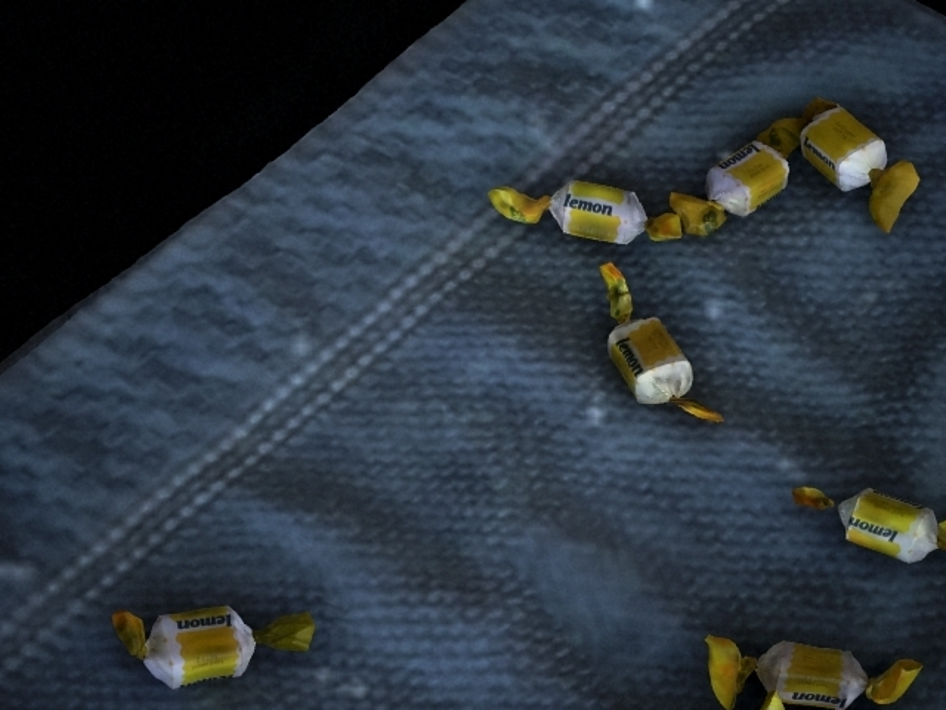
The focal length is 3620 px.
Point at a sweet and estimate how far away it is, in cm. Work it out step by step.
Position in the image: (753, 164)
Edges: (731, 155), (764, 203)
Apparent span = √((764 − 731)² + (203 − 155)²) = 58 px
True span ≈ 1.6 cm
Distance from the camera = focal length × true span / apparent span = 3620 × 1.6 / 58 = 99.9 cm
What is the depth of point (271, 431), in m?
0.925
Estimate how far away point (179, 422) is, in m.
0.925
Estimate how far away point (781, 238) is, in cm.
96.9
